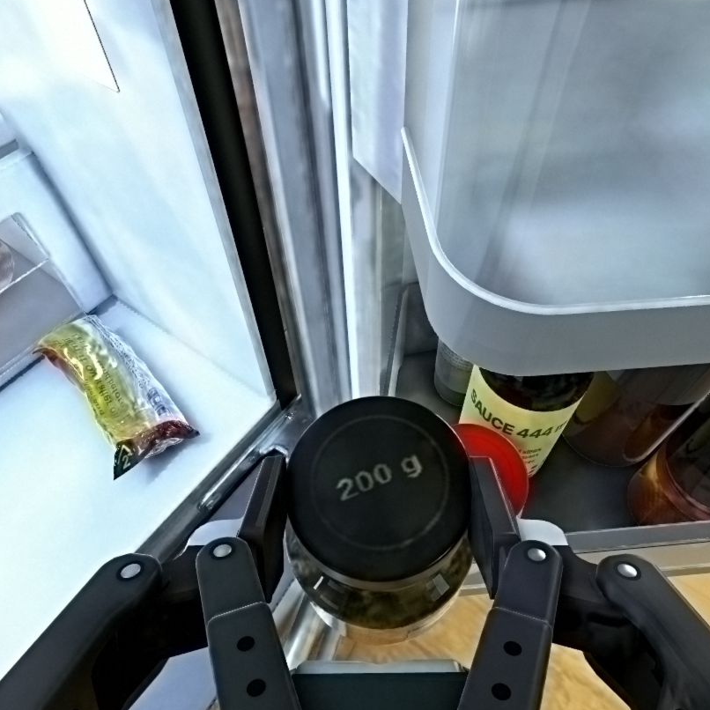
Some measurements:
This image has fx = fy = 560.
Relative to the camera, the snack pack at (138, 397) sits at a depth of 45.5 centimeters.
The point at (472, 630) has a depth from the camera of 117.9 centimeters.
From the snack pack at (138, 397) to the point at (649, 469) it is 37.9 centimeters.
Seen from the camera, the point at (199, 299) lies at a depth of 42.2 centimeters.
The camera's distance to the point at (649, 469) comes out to 35.5 centimeters.
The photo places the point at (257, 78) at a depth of 21.4 centimeters.
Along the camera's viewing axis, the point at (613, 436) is 36.5 centimeters out.
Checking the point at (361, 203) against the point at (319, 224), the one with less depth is the point at (361, 203).
